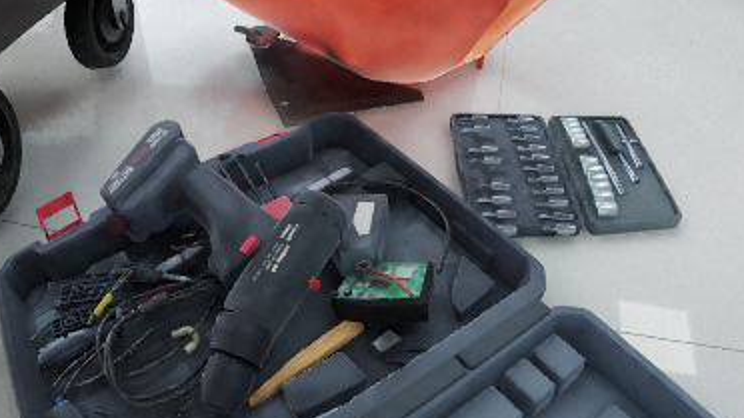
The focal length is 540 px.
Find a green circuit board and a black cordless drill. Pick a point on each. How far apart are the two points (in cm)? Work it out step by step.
Green circuit board: at (383, 291), depth ≈ 42.4 cm
Black cordless drill: at (287, 257), depth ≈ 38.9 cm
Offset across the image ≈ 7.3 cm
Depth offset = 42.4 - 38.9 = 3.5 cm
Distance = sqrt(offset across the image^2 + depth offset^2) = sqrt(7.3^2 + 3.5^2) = 8.1 cm
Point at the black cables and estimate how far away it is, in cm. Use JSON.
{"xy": [91, 323], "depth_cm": 40.2}
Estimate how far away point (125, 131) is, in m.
0.636
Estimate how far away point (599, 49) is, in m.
0.879
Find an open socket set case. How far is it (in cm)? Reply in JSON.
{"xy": [545, 195], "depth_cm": 56.0}
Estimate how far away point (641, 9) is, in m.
1.085
